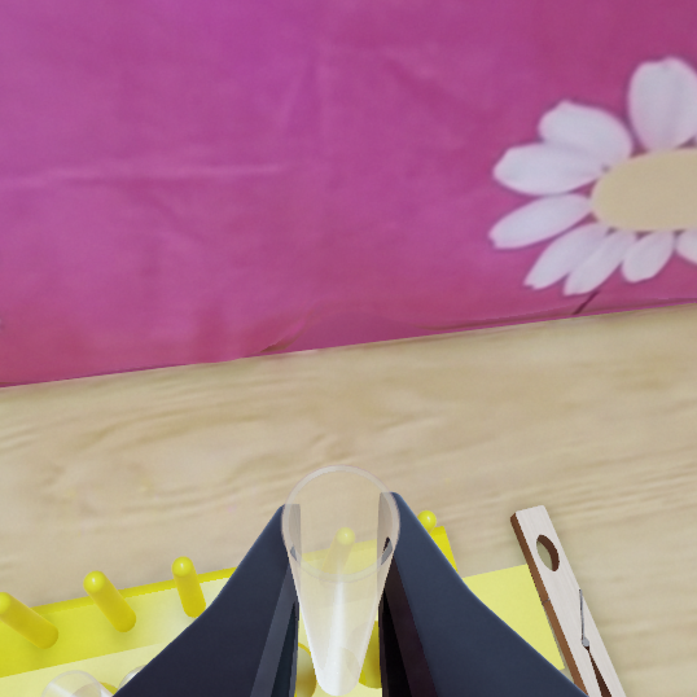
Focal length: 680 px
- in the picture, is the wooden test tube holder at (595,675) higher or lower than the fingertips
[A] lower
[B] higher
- A
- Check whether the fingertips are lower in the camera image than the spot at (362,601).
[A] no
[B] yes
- A
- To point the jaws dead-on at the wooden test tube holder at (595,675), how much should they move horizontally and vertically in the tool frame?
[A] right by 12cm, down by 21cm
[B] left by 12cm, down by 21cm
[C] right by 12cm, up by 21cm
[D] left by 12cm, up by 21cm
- A
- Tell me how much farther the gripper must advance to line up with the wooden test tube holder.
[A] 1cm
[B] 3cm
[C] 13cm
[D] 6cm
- C
